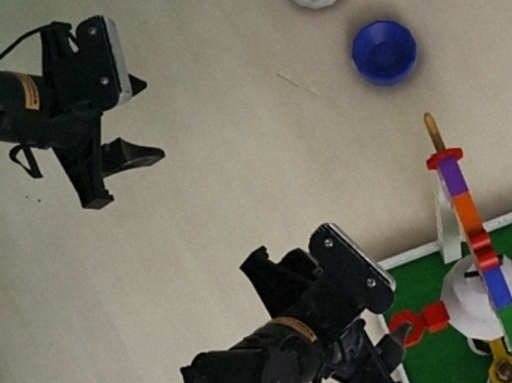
Query: What's the spatial distance between the heart seen at column 480, row 247 and the yellow linked rings seen at column 498, row 359? Give it in meters. Tell me briefly.
Result: It's about 0.24 metres.
Query: need width of the blue dish seen at column 387, row 57
Give it in meters. Tell me briefly.
Result: The blue dish seen at column 387, row 57: about 0.06 metres.
Query: Would you say the heart or the blue dish seen at column 387, row 57 is farther from the camera? Tell me briefly.
Result: Looks like the blue dish.
